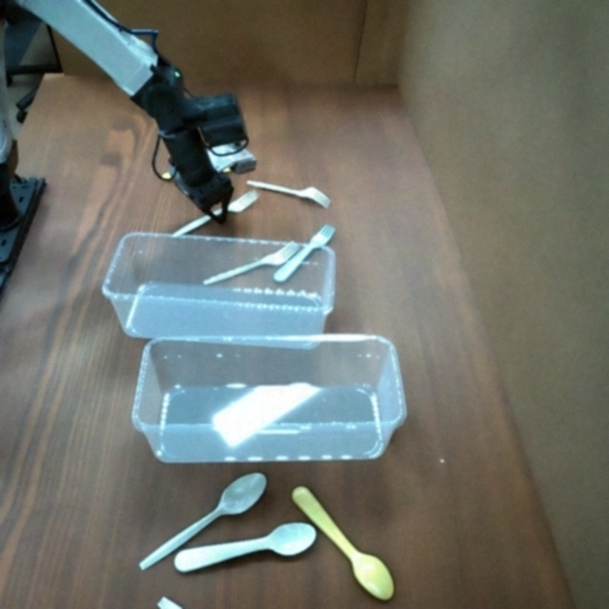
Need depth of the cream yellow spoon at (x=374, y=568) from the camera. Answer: 638mm
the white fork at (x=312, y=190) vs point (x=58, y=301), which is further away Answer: The white fork at (x=312, y=190)
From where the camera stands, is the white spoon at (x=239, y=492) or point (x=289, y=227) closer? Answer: The white spoon at (x=239, y=492)
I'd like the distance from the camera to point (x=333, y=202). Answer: 1088mm
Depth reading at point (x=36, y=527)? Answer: 668mm
